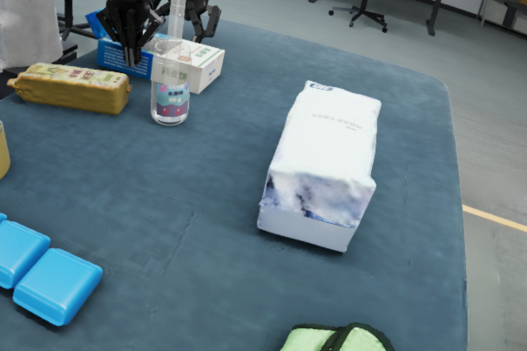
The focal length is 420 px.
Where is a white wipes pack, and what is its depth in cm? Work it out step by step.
Location: (313, 198)
Opposite edges: (275, 152), (371, 178)
Span in the image = sqrt((371 - 275)^2 + (178 - 152)^2) = 99 px
True span: about 9.9 cm
Depth = focal length * true span / span in the image = 420 * 9.9 / 99 = 42.0 cm
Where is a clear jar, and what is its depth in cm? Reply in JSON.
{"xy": [177, 71], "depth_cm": 55.4}
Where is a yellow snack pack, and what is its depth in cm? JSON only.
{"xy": [88, 91], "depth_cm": 57.2}
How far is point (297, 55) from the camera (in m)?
0.935
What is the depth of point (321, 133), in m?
0.447
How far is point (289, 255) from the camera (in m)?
0.430
